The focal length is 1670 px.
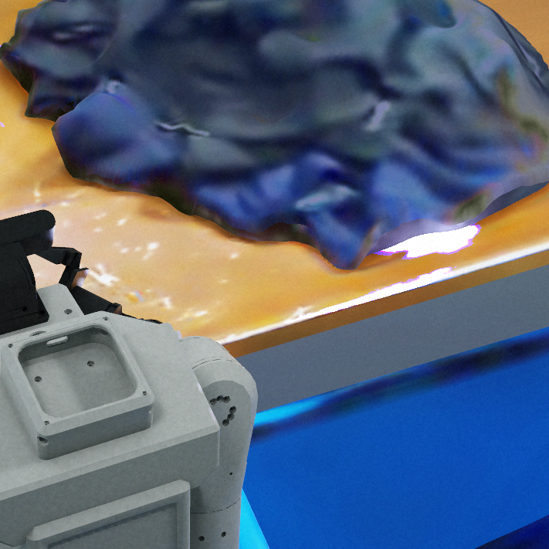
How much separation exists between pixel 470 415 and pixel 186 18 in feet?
2.62

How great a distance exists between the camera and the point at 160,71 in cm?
273.8

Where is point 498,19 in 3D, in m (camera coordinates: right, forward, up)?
(0.375, 2.808, 0.427)

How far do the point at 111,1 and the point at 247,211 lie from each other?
486 millimetres

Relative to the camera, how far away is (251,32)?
2.72m

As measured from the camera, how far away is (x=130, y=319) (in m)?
1.88

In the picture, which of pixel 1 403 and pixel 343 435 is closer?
pixel 1 403

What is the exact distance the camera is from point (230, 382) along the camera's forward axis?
6.642 ft

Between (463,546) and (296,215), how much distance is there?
69.9cm

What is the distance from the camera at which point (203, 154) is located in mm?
2618

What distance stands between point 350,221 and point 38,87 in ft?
2.04

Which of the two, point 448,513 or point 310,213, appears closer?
point 310,213

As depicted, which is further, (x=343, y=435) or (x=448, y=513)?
(x=448, y=513)

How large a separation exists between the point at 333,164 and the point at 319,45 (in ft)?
0.69

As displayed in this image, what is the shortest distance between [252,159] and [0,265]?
736 mm

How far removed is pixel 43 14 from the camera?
288.9 cm

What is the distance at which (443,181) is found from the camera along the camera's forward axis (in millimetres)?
2612

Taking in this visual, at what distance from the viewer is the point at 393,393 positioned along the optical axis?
2563mm

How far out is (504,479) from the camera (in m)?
2.81

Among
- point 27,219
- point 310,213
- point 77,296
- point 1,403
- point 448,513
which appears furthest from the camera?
point 448,513

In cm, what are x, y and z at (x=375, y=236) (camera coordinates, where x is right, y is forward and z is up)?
(15.2, 252.0, 5.7)

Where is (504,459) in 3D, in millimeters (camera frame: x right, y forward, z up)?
(382, 2781, -308)

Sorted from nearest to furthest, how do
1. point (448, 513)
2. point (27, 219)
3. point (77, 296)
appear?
point (27, 219)
point (77, 296)
point (448, 513)
